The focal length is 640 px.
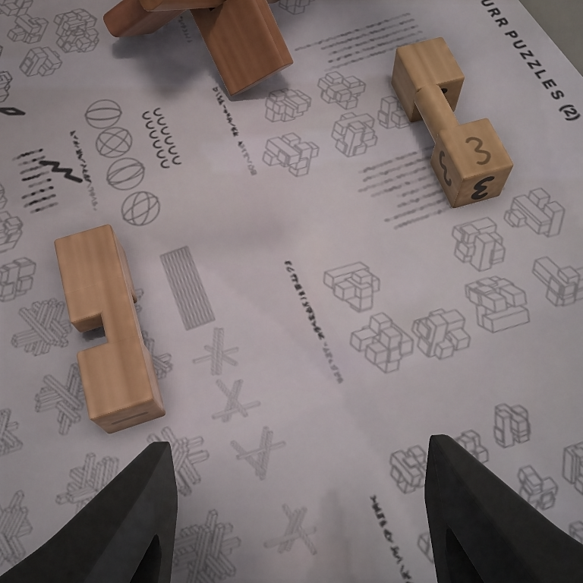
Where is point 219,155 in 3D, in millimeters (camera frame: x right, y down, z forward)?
(-27, -51, 239)

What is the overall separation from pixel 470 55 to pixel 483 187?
2.79 inches

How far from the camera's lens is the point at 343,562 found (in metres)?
0.177

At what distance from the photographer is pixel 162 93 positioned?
253 millimetres

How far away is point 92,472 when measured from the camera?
0.190 m

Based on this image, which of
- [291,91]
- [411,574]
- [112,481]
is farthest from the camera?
[291,91]

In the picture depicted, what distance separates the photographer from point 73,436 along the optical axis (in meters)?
0.195

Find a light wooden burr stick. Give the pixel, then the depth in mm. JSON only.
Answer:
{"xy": [92, 255], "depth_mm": 201}

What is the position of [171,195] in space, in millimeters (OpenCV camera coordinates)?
(-43, -35, 232)

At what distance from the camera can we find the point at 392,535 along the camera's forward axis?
180 millimetres

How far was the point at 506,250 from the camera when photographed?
0.218 meters

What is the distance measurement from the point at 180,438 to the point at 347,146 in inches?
4.77

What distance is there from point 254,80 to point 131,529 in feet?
0.628

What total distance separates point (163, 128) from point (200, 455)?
0.126 m

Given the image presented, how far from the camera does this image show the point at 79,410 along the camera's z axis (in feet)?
0.651

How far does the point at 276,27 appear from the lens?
233mm

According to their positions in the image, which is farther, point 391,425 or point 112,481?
point 391,425
